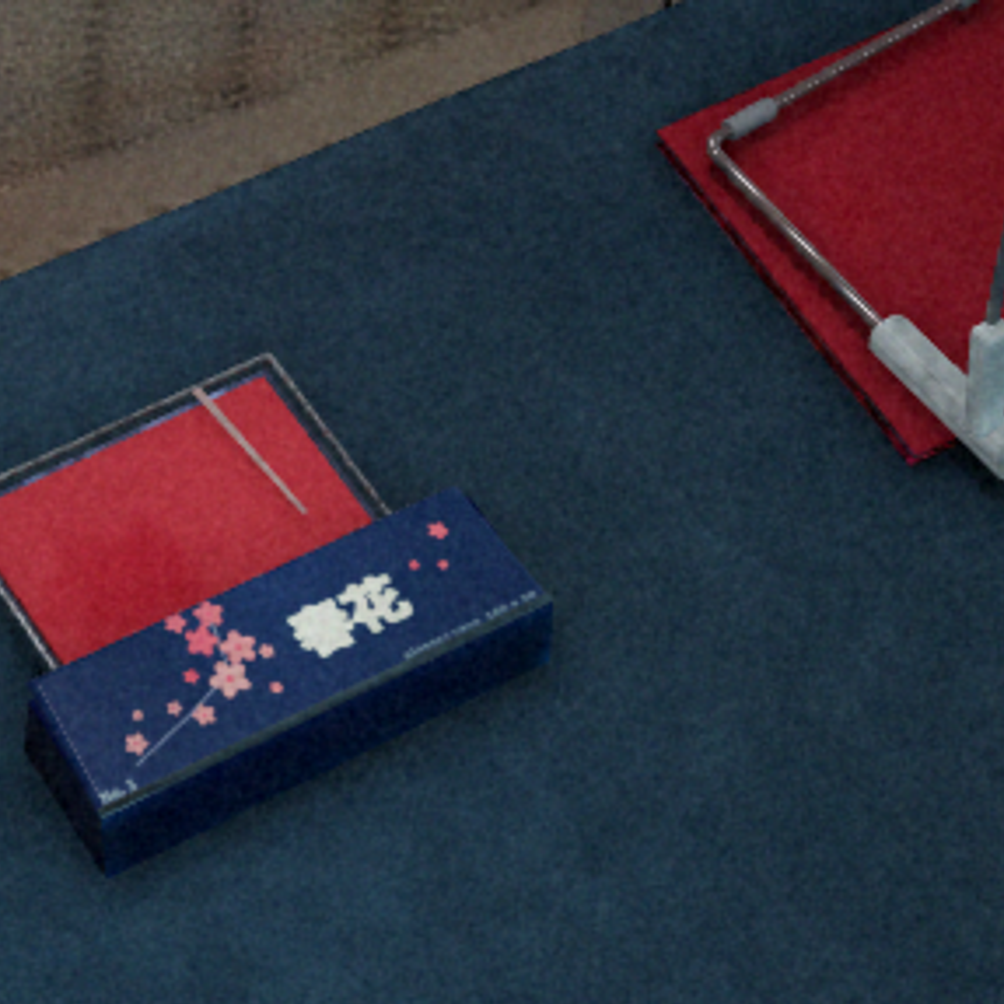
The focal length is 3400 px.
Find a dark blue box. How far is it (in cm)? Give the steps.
Position in the image: (120, 771)
Opposite edges: (49, 790), (517, 559)
Span in the image = √((517 − 49)² + (790 − 559)²) = 522 px
Real span ≈ 16.7 cm
Distance = focal length × real span / span in the image = 3400 × 16.7 / 522 = 108.8 cm
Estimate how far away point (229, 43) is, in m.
1.530
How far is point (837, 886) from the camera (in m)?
1.066
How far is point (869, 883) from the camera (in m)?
1.067
